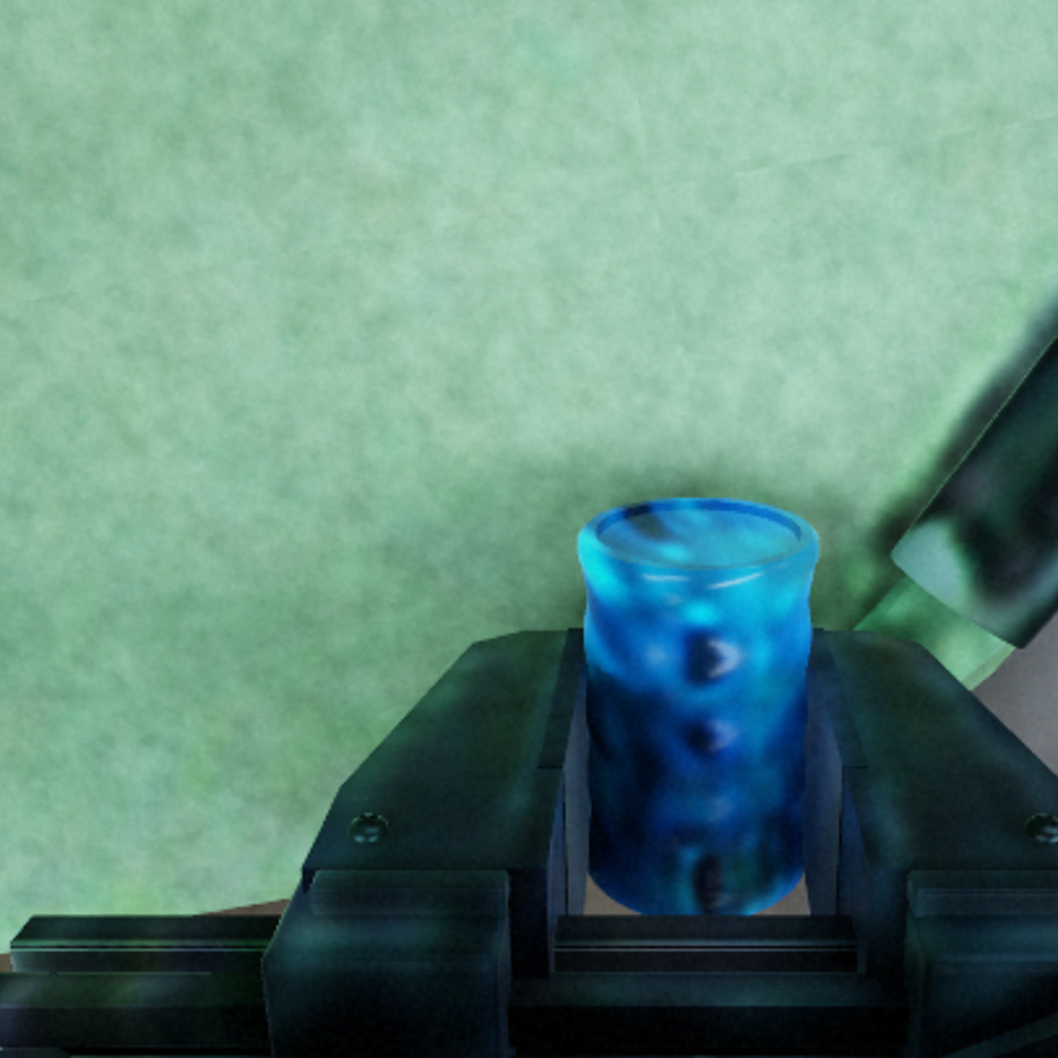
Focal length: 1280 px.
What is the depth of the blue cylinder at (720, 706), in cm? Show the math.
Actual size ~ 2.1 cm
Edge pixels: (586, 706), (807, 706)
Size in pixels = 807 - 586 = 221 px
Distance from the camera = focal length * actual size / size in pixels = 1280 * 2.1 / 221 = 12.2 cm
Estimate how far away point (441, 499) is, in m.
0.134
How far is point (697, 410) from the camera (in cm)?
13.1
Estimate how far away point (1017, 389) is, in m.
0.126
